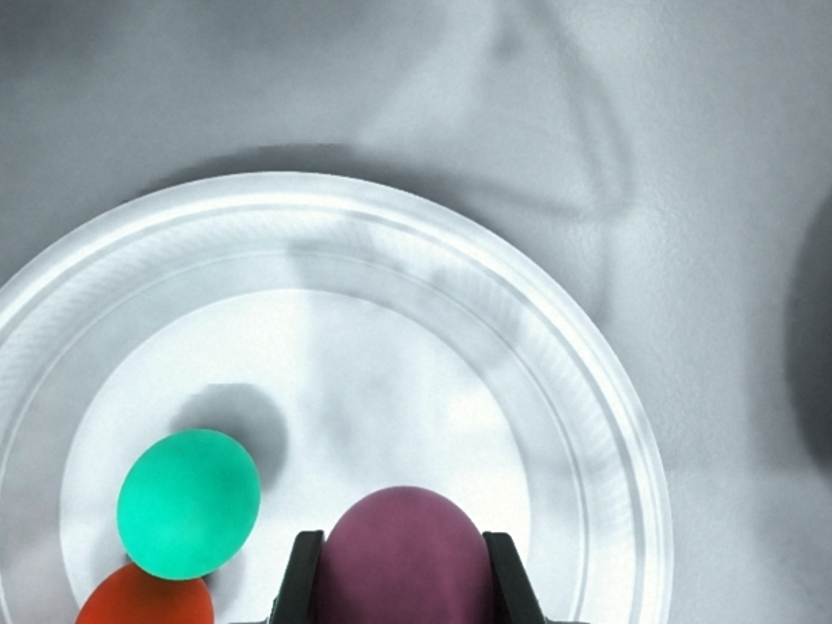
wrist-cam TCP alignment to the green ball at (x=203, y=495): Left 5.3 centimetres, then up 0.9 centimetres.
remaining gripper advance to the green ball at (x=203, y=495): 1.9 centimetres.
